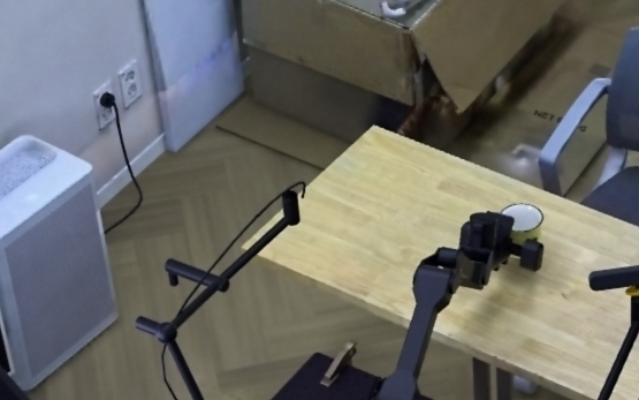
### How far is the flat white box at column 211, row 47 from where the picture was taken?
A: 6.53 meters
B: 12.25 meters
A

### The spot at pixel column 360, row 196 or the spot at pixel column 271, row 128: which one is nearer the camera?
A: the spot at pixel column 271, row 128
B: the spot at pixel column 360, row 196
B

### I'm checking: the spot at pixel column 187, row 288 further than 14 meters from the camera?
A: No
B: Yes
A

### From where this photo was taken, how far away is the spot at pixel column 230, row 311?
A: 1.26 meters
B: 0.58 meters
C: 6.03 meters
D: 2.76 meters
C

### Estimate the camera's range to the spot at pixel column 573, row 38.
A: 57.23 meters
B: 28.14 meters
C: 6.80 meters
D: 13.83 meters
C

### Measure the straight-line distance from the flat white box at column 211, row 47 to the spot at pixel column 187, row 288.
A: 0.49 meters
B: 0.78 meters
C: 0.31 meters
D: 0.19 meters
B

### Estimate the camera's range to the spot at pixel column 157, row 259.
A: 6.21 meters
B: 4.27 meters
A

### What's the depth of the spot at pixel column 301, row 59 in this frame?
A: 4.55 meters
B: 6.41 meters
B

